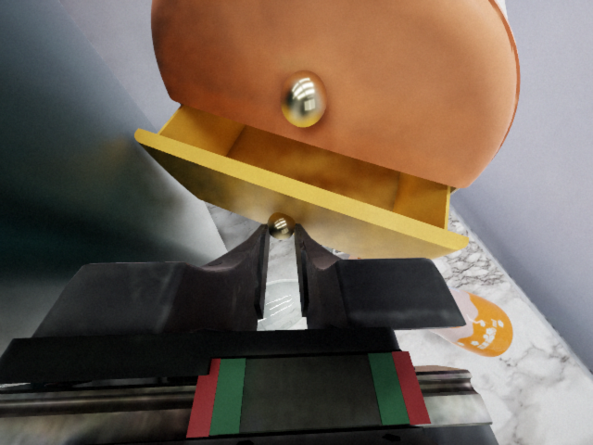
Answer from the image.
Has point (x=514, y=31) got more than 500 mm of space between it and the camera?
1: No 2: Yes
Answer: 1
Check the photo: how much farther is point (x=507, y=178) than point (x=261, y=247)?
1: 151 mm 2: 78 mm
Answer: 1
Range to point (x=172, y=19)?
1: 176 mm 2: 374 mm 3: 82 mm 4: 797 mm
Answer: 3
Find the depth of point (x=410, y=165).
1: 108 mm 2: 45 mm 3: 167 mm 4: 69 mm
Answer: 1
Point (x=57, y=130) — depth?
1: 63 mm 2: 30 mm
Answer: 1
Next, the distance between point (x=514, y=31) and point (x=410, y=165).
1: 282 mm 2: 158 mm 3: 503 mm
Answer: 1
